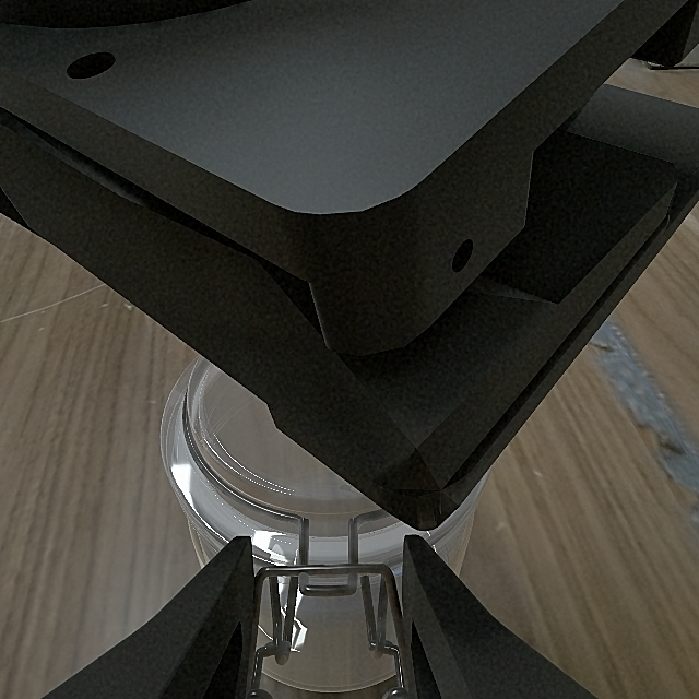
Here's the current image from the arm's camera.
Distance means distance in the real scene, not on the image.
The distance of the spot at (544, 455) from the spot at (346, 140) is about 22.1 cm.
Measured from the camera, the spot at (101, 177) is 5.0 cm away.
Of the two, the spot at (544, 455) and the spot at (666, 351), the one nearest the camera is the spot at (544, 455).
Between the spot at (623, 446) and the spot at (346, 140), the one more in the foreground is the spot at (346, 140).
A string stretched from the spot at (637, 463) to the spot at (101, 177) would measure 23.4 cm.
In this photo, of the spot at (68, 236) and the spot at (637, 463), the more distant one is the spot at (637, 463).
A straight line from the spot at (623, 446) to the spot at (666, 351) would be 6.8 cm long.
